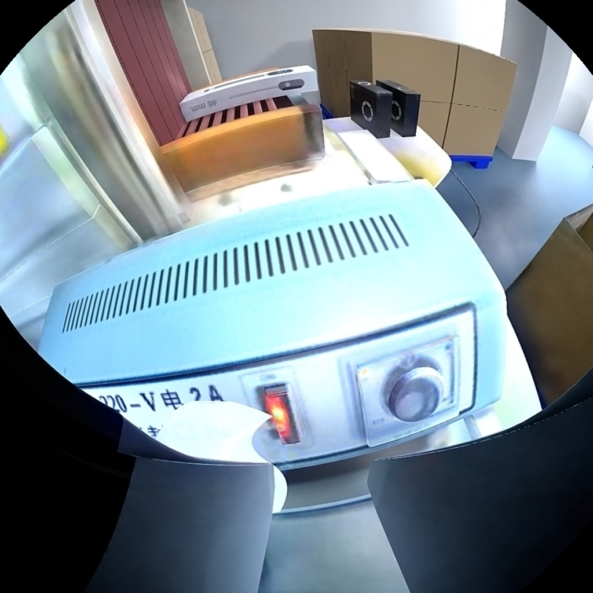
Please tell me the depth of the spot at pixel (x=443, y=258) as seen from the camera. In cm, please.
~12.0 centimeters.
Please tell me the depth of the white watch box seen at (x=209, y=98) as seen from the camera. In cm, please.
~31.5 centimeters.
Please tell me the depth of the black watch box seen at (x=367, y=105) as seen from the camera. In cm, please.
~49.5 centimeters.
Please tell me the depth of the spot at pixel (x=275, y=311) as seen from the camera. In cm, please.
~11.8 centimeters.
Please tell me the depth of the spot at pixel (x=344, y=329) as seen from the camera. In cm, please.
~10.9 centimeters.
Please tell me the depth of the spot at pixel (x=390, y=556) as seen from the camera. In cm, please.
~6.9 centimeters.
